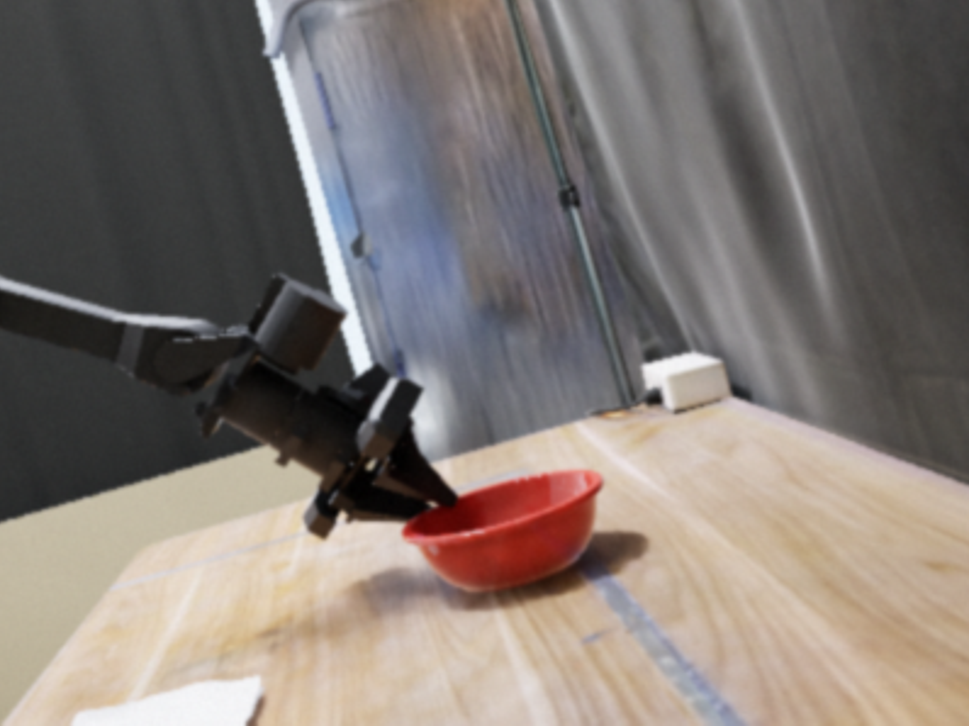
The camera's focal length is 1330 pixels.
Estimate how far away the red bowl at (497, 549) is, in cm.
101.6
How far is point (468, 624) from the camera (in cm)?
94.8
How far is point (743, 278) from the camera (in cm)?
136.2
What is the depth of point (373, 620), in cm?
103.1
